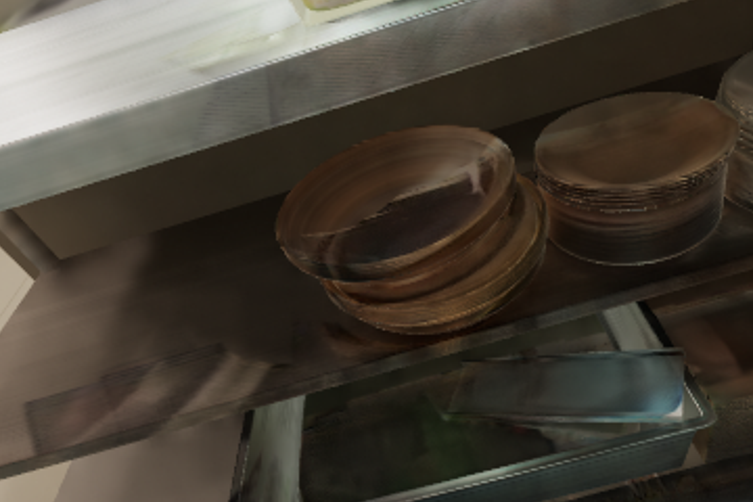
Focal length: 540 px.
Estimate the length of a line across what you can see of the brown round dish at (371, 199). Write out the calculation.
Real size: about 27.6 cm
Edge pixels: (284, 251), (514, 159)
Apparent size = sqrt((514 - 284)^2 + (251 - 159)^2) = 248 px
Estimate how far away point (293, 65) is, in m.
0.35
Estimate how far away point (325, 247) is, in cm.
63.1
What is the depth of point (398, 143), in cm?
71.5
